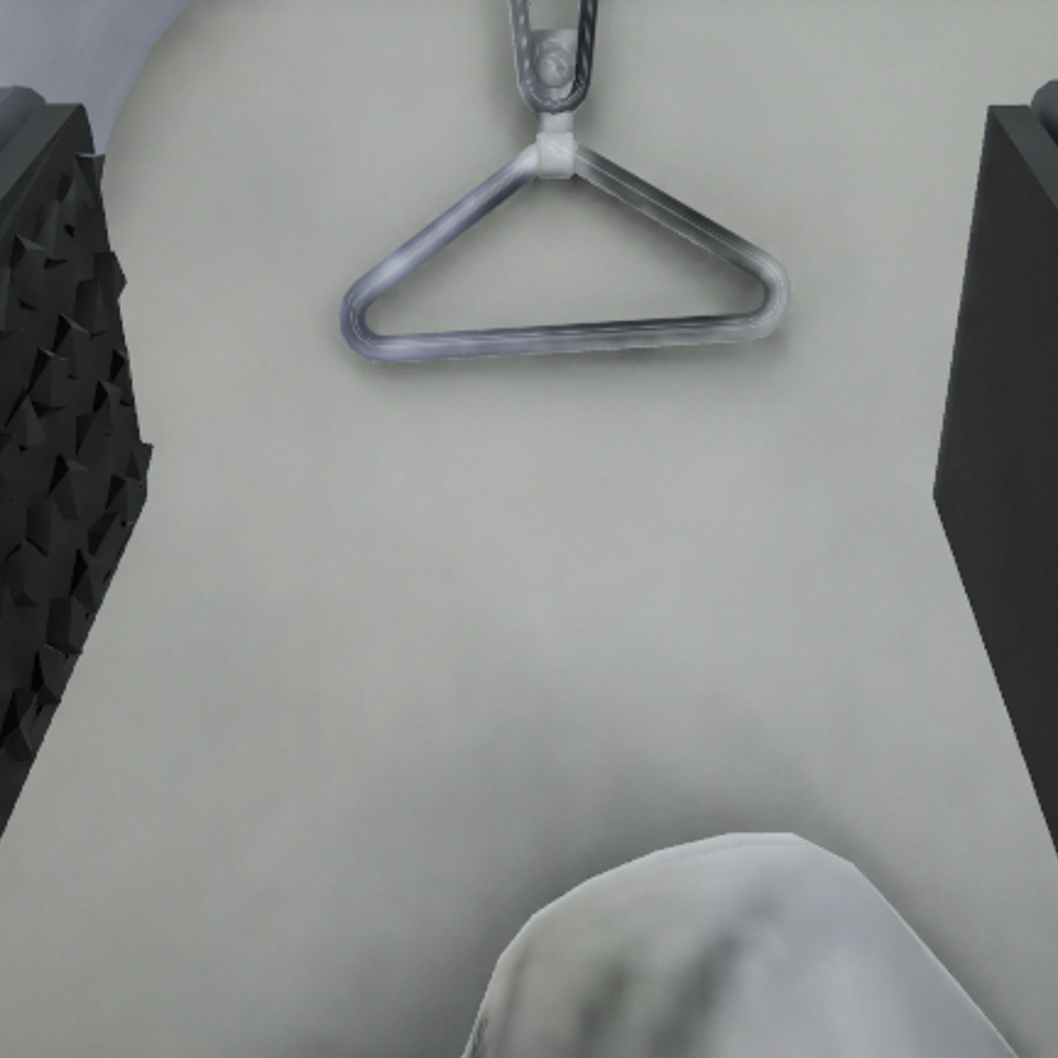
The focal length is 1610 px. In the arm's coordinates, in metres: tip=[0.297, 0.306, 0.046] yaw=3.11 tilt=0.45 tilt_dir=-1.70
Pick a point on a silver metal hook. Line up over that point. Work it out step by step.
Silver metal hook: pixel (542, 84)
Going straight down, the gripper lands at: (522, 313)
Gap right in the picture ≈ 0.002 m
Gap up in the picture ≈ 0.024 m
Picture right, in the arm's axes = (cos(yaw), sin(yaw)) = (cos(3.11), sin(3.11)) = (-1.000, 0.032)
Picture up, in the arm's axes = (-sin(yaw), cos(yaw)) = (-0.032, -1.000)
Move = gap right · picture right + gap up · picture up = 0.002 · (-1.000, 0.032) + 0.024 · (-0.032, -1.000) = (-0.003, -0.024) m
Target = tip + move = (0.297, 0.306) + (-0.003, -0.024) = (0.294, 0.282) m
Length of the move = √((-0.003)² + (-0.024)²) = 0.024 m
Lined up before moving (within 0.02 m)? 0.024 ≥ 0.02, so no
